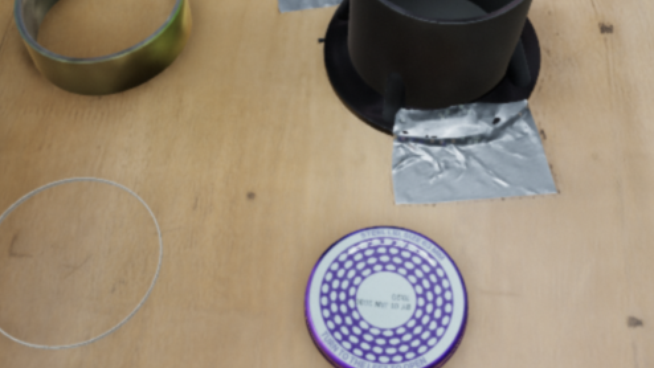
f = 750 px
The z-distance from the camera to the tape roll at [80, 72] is 351 millimetres.
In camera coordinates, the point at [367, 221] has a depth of 329 millimetres.
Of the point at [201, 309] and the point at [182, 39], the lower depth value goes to the point at [201, 309].
